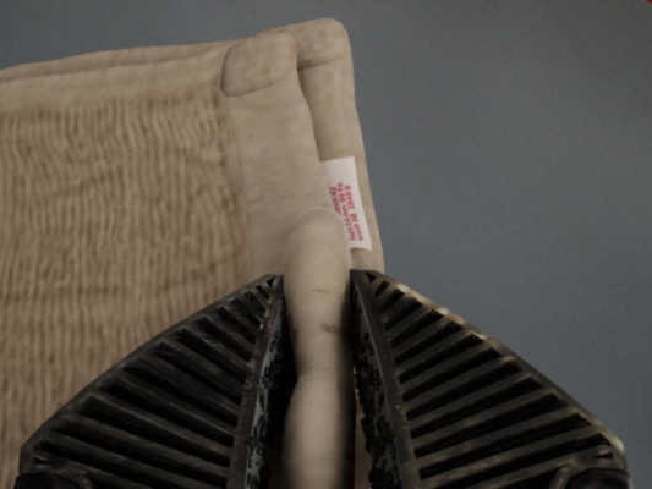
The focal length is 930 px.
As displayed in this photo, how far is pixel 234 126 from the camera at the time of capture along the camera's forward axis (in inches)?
7.73

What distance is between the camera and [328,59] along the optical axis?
20.5cm

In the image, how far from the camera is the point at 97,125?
0.205 metres

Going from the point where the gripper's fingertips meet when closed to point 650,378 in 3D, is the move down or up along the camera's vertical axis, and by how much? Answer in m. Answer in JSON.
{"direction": "down", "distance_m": 0.244}

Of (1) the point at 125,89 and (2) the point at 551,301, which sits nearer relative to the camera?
(1) the point at 125,89

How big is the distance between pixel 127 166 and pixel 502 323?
149.4 cm

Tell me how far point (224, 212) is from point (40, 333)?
0.042 metres

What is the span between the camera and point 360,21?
1.795m

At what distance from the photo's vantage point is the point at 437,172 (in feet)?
5.649

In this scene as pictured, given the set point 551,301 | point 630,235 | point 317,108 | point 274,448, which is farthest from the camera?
point 630,235

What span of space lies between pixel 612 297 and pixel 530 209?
23.3cm

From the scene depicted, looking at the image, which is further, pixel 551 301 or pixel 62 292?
pixel 551 301

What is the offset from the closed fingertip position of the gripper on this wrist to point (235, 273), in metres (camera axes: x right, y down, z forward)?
(-0.016, -0.003, 0.019)

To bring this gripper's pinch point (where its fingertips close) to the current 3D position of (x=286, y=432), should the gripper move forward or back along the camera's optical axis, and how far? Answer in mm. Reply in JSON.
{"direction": "back", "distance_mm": 27}

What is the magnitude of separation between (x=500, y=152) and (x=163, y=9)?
70.1 centimetres

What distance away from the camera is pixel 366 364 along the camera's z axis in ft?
0.442

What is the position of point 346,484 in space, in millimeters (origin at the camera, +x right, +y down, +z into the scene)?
(3, 32, 125)

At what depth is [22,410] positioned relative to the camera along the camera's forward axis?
0.565 ft

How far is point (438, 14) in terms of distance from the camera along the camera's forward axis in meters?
1.913

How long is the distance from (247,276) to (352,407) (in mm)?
40

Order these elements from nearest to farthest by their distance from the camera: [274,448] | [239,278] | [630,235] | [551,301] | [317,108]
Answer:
[274,448] → [239,278] → [317,108] → [551,301] → [630,235]

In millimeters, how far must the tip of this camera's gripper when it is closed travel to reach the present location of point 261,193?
37

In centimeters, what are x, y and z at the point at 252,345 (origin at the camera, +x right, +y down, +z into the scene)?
(-1.0, 1.4, 12.8)

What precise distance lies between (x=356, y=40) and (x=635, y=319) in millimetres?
760

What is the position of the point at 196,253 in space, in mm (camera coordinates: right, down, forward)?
(-25, 2, 179)

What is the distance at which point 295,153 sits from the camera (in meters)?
0.188

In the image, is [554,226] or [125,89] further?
[554,226]
